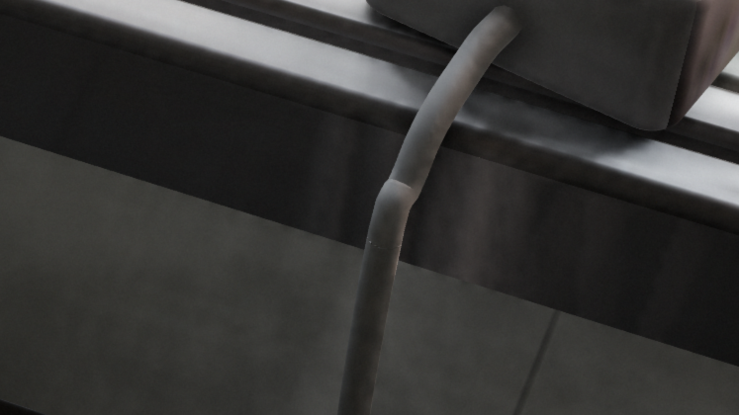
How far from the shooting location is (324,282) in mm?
1438

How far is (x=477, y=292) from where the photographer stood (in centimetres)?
144.6

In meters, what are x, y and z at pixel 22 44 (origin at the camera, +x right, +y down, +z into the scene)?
(-0.075, -0.035, 0.433)

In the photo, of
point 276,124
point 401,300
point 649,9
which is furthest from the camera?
point 401,300

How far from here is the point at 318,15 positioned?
433mm

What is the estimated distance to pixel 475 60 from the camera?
1.302 ft

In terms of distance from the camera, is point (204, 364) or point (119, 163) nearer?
point (119, 163)

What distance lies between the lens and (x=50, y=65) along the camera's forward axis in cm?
43.4

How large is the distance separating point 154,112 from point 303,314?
98.5 cm

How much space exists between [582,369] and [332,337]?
0.175 m

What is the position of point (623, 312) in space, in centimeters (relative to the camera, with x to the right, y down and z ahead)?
(5.4, 2.2, 42.4)

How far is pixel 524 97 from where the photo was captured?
433 mm

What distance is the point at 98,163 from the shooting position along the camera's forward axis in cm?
44.8

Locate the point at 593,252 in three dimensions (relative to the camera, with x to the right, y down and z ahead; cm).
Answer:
(4.6, 0.9, 41.6)

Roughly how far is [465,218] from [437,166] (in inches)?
0.56

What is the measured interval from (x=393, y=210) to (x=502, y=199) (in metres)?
0.034

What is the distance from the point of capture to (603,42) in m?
0.402

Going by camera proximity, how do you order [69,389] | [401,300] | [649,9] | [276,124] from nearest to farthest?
[649,9] → [276,124] → [69,389] → [401,300]

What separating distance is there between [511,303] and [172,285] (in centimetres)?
24.3

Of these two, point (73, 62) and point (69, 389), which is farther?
point (69, 389)

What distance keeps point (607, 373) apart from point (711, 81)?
994mm

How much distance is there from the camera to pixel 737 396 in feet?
4.580

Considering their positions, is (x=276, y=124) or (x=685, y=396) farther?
(x=685, y=396)
